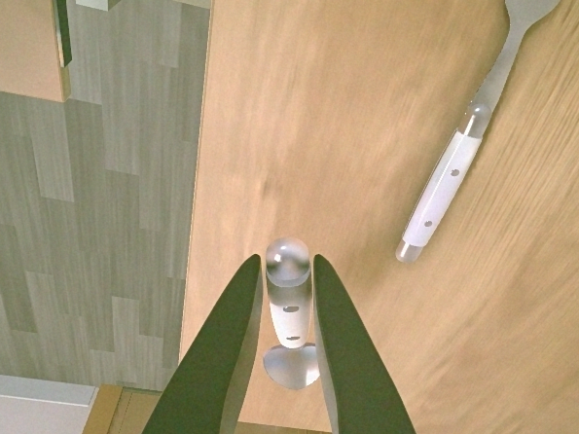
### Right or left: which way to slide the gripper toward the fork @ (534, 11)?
Right

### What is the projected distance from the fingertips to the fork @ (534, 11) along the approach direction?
9.4 cm

